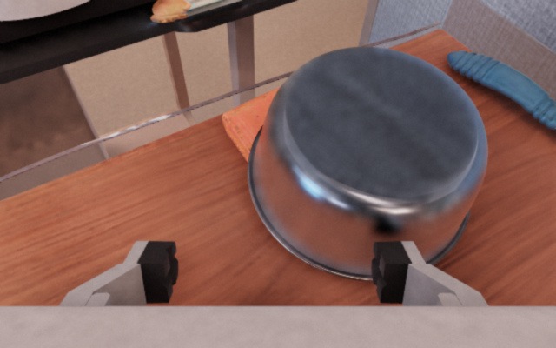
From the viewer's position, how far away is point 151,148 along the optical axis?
0.234 metres

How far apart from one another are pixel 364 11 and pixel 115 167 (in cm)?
155.0

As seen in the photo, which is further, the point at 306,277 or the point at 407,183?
the point at 306,277

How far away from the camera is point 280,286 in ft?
0.617

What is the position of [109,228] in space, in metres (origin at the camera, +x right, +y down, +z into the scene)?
(-0.083, 0.027, 0.203)

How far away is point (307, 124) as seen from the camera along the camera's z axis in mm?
174

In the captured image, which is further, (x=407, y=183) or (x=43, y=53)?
(x=43, y=53)

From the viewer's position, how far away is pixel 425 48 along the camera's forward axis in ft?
0.969

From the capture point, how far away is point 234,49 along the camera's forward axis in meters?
0.507

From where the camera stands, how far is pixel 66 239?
199 mm

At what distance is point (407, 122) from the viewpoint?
0.177 metres

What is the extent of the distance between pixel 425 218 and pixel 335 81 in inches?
2.88

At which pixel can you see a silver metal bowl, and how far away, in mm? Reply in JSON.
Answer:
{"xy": [359, 148], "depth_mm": 169}

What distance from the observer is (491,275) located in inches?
7.66

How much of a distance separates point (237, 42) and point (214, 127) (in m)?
0.283

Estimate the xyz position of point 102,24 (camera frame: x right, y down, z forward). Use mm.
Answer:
(-133, -113, 310)

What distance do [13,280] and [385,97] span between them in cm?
18.8

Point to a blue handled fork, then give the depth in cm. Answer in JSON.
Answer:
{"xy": [544, 110], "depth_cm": 24.1}

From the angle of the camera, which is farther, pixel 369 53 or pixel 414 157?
pixel 369 53
